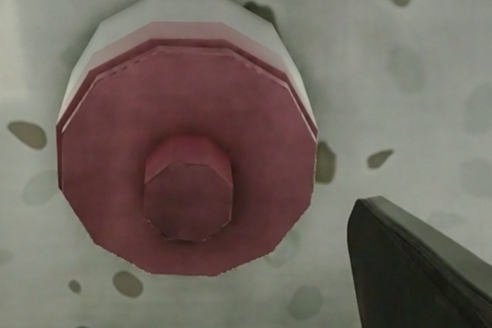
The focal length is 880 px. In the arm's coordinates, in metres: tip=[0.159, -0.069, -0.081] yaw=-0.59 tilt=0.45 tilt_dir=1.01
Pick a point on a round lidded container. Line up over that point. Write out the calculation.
Round lidded container: pixel (143, 21)
Spot straight below the gripper: (172, 129)
Gap right in the picture ≈ -0.006 m
Gap up in the picture ≈ 0.015 m
Picture right, in the arm's axes = (cos(yaw), sin(yaw)) = (cos(-0.59), sin(-0.59)) = (0.831, -0.556)
Picture up, in the arm's axes = (-sin(yaw), cos(yaw)) = (0.556, 0.831)
Move = gap right × picture right + gap up × picture up = -0.006 × (0.831, -0.556) + 0.015 × (0.556, 0.831) = (0.003, 0.016) m
Goal = tip + move = (0.159, -0.069) + (0.003, 0.016) = (0.162, -0.053) m
Length of the move = √(0.003² + 0.016²) = 0.016 m
Lined up to begin with (within 0.02 m)? 0.016 < 0.02, so yes
